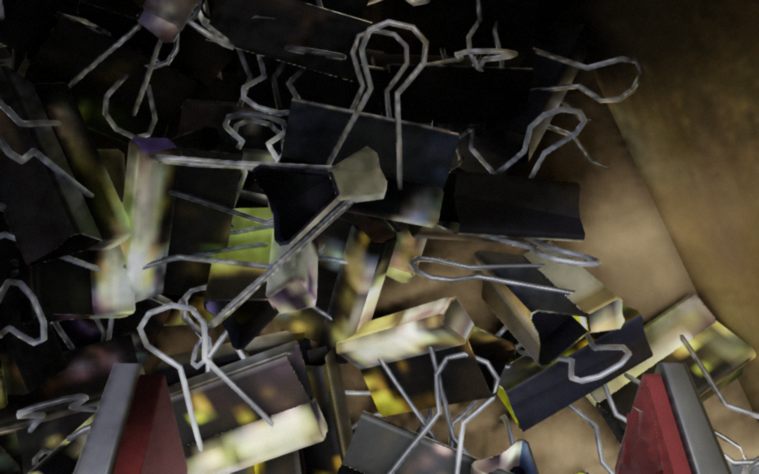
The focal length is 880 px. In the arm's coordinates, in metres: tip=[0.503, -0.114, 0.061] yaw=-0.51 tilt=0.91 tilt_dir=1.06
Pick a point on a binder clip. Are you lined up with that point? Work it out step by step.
Binder clip: at (409, 161)
Where the gripper would land if lowered vertically: (387, 416)
Offset right in the image ≈ 0.006 m
Offset up in the image ≈ 0.062 m
Image right, in the arm's axes = (cos(yaw), sin(yaw)) = (cos(-0.51), sin(-0.51)) = (0.873, -0.488)
Image up, in the arm's axes = (-sin(yaw), cos(yaw)) = (0.488, 0.873)
Move = offset right * image right + offset up * image up = 0.006 * (0.873, -0.488) + 0.062 * (0.488, 0.873) = (0.035, 0.051) m
New position = tip + move = (0.503, -0.114) + (0.035, 0.051) = (0.538, -0.063) m
Distance to move = sqrt(0.035^2 + 0.051^2) = 0.062 m
Lined up (within 0.02 m)? 0.062 >= 0.02, so no
